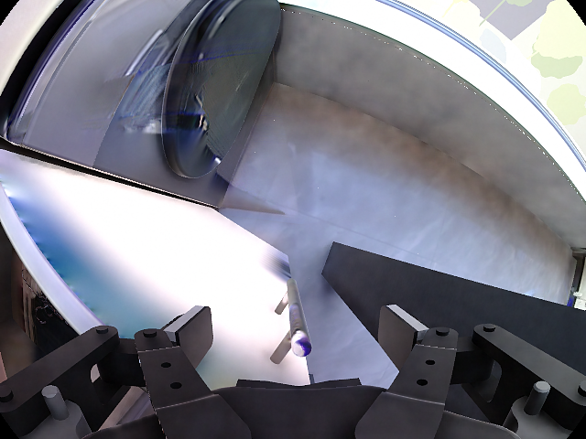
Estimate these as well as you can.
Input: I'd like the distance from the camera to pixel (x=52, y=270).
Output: 77mm
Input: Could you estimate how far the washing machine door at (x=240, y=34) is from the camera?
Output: 373mm
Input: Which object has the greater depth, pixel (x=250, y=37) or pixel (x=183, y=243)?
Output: Pixel (x=250, y=37)
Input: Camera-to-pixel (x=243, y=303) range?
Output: 211mm
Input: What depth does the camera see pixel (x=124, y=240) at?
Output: 165mm
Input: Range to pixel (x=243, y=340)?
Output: 146mm
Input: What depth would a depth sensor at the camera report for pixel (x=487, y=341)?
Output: 53mm
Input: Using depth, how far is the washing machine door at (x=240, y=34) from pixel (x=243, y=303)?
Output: 476mm
